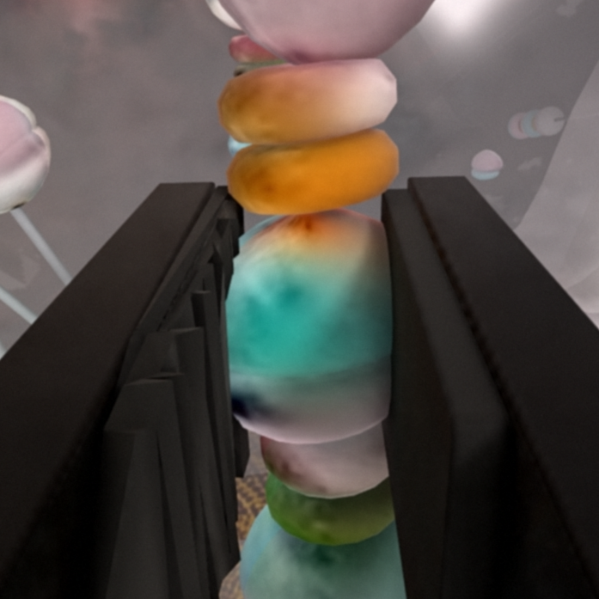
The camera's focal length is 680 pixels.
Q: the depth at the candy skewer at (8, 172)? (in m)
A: The depth of the candy skewer at (8, 172) is 0.159m.
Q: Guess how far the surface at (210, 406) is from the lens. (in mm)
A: The estimated depth of the surface at (210, 406) from the camera is 55mm.
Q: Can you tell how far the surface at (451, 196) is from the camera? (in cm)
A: The camera is separated from the surface at (451, 196) by 6.9cm.
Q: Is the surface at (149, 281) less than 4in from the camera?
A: Yes
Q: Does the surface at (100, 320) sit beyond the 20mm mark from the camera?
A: Yes
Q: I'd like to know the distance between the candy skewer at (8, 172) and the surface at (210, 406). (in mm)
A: distance from the candy skewer at (8, 172) to the surface at (210, 406) is roughly 126mm
